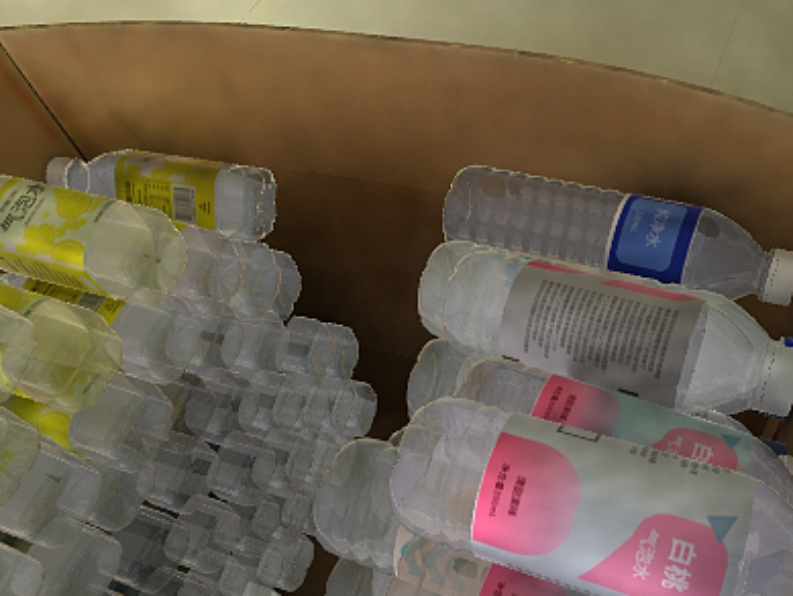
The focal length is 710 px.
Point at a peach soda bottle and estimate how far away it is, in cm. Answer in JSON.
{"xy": [543, 509], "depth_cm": 24.1}
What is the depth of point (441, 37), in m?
1.163
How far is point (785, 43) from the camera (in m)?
1.070
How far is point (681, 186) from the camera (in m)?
0.440
